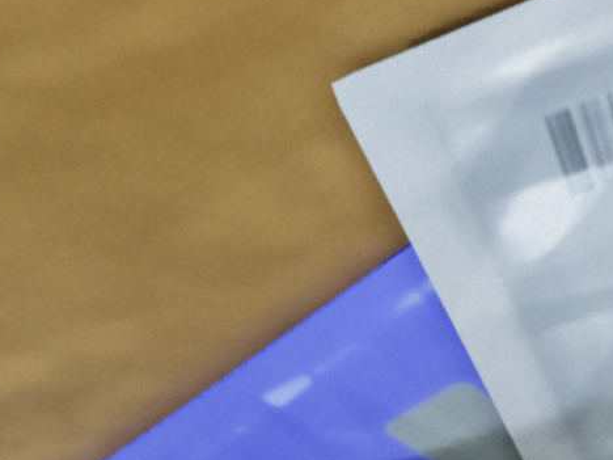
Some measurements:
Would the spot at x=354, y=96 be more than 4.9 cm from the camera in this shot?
yes
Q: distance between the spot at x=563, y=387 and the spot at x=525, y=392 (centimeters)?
about 0.5 cm
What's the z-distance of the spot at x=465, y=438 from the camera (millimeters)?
about 115 mm
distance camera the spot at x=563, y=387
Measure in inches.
about 4.2 in
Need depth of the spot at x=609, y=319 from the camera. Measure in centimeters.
about 9.8 cm
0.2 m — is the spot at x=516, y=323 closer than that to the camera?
yes
